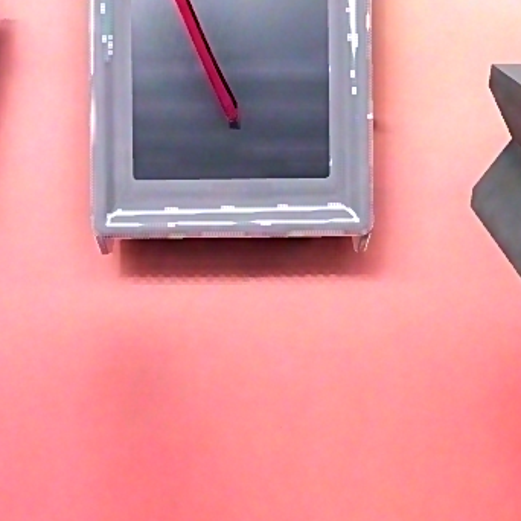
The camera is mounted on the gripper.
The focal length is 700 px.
Does the end effector have to travel left to line up with point (459, 320)? Answer yes or no. No.
What's the left-right, up-down, front-back correction to get the jaws on the red-black wire at (210, 64)? Left 4 mm, then up 2 mm, then forward 30 mm.
How far to go forward till I'm level with point (459, 320)? 29 mm.
